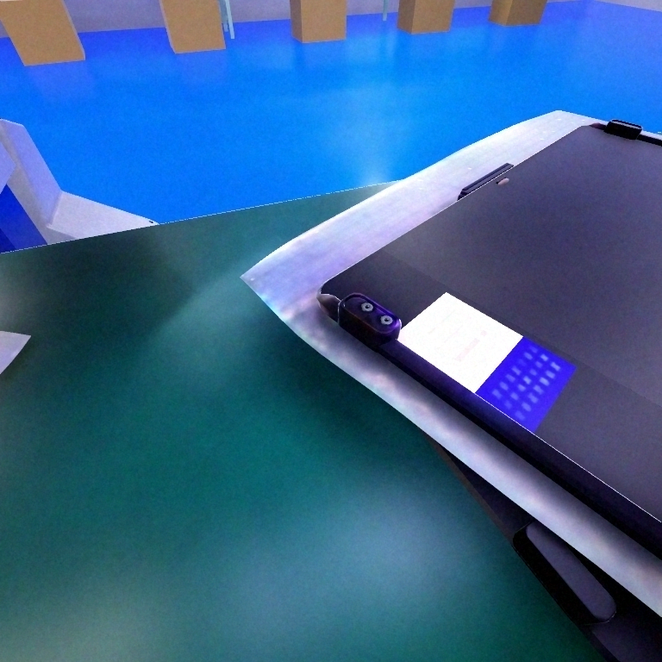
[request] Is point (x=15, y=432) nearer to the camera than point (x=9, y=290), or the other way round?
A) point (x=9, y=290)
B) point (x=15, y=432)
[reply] B
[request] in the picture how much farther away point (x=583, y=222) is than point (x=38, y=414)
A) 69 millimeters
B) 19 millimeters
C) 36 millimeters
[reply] C
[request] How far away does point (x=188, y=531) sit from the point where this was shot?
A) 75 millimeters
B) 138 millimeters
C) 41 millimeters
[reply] B
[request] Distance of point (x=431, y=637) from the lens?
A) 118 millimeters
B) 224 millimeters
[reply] A
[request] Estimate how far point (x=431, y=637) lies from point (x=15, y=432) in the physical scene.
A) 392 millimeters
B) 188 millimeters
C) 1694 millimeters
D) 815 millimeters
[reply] B
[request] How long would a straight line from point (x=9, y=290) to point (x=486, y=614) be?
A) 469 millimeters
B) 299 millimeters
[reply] B
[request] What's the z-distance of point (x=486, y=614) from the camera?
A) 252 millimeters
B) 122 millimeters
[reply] B
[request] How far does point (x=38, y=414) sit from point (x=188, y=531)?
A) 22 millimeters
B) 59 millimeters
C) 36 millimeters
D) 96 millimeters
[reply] D
